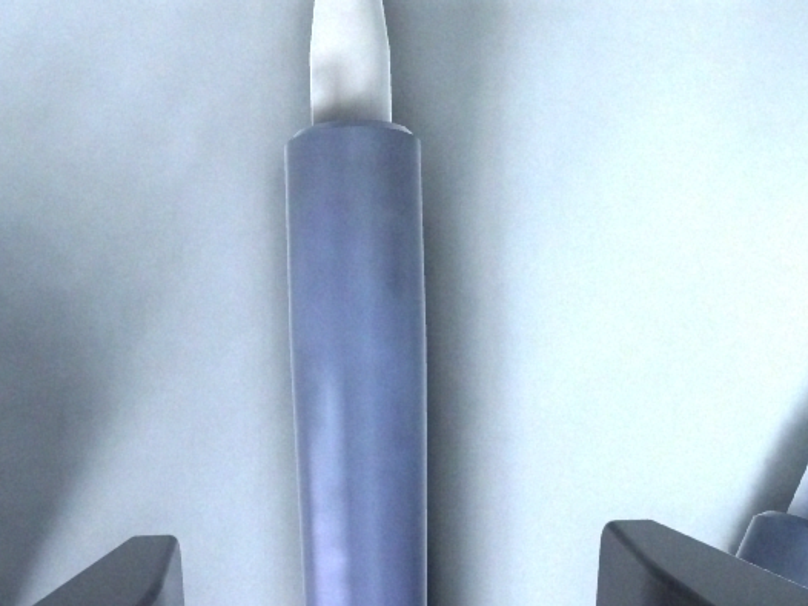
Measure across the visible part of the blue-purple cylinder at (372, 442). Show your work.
Real size ~ 1.6 cm
Edge pixels: (295, 445), (426, 441)
Apparent size = sqrt((426 - 295)**2 + (445 - 441)**2) = 131 px
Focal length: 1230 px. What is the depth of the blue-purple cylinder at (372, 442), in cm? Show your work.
Distance = focal length * real size / apparent size = 1230 * 1.6 / 131 = 15.0 cm
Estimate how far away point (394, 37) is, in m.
0.16
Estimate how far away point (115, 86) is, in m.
0.16
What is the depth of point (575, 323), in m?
0.16
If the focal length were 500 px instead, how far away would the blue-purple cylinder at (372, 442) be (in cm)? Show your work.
Distance = focal length * real size / apparent size = 500 * 1.6 / 131 = 6.1 cm
